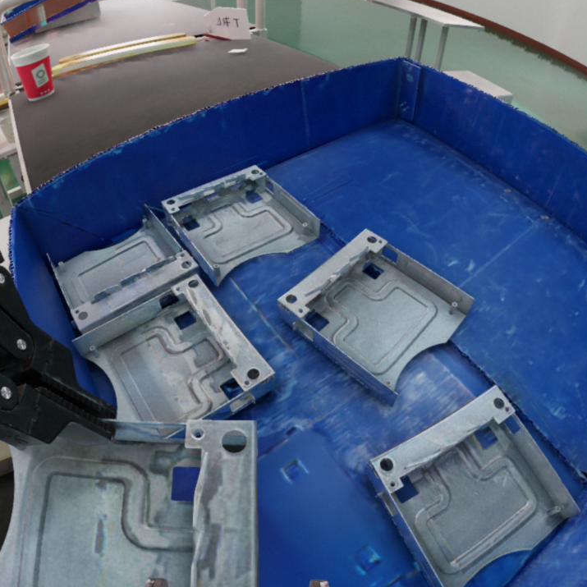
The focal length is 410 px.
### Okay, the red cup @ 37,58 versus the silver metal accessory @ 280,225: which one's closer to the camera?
It looks like the silver metal accessory is nearer.

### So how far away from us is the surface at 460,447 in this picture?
26 centimeters or so.

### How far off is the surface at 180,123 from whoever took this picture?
Depth: 37 centimeters.

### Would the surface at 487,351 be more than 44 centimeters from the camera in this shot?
No

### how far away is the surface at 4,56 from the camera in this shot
Roughly 67 centimeters from the viewpoint.

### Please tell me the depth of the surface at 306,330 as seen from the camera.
Approximately 32 centimeters.

